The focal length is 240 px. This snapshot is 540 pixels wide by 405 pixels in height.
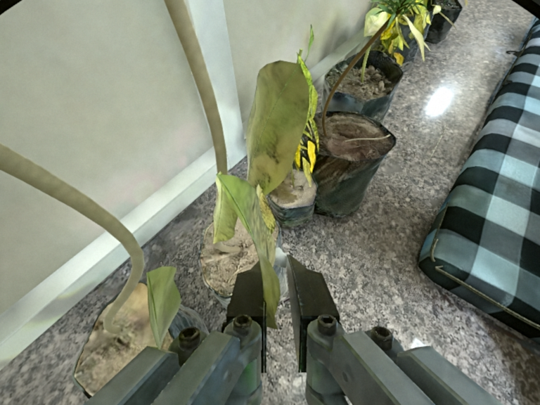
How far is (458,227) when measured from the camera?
355mm

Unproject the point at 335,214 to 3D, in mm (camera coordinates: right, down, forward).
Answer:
(108, 19, 404)

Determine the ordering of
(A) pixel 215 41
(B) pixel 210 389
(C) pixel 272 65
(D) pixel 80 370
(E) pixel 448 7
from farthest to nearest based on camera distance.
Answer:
1. (E) pixel 448 7
2. (A) pixel 215 41
3. (D) pixel 80 370
4. (C) pixel 272 65
5. (B) pixel 210 389

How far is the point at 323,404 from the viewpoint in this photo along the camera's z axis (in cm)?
6.3

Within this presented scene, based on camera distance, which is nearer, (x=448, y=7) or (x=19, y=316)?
(x=19, y=316)

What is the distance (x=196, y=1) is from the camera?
258 mm

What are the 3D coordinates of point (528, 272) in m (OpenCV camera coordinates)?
(0.336, 0.091, 0.317)

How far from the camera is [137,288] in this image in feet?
0.816

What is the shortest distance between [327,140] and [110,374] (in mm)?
369

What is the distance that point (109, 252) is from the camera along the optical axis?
349mm

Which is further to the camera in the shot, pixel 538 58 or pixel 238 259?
pixel 538 58

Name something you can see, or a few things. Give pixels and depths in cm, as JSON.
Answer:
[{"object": "small plant bag", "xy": [297, 193], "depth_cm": 35.3}]

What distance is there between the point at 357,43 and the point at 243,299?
0.755 m

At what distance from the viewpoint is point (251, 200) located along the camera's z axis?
6.3cm

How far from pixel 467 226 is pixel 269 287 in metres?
0.407

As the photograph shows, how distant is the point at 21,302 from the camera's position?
1.033 feet

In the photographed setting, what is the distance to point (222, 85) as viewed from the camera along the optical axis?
348mm

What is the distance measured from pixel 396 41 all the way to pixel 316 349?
63.2 cm
